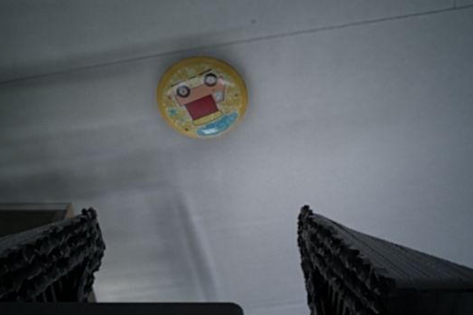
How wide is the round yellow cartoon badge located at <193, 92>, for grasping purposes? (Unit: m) Roughly 0.042 m.
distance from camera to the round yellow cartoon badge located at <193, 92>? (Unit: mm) The round yellow cartoon badge located at <193, 92> sits about 206 mm away.
